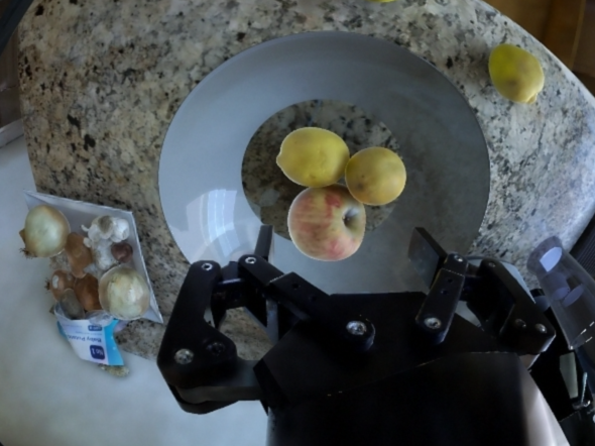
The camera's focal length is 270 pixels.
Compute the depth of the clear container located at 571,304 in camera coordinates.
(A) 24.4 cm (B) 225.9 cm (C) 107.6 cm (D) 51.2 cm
A
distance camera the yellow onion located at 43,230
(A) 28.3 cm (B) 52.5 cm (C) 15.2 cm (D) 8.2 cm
A
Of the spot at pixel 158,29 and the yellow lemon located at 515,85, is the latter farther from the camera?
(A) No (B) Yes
A
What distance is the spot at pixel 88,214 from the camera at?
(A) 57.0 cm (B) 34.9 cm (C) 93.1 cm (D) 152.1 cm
B
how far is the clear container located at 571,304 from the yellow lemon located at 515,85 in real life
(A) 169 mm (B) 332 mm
B
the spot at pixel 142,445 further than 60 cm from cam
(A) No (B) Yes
A
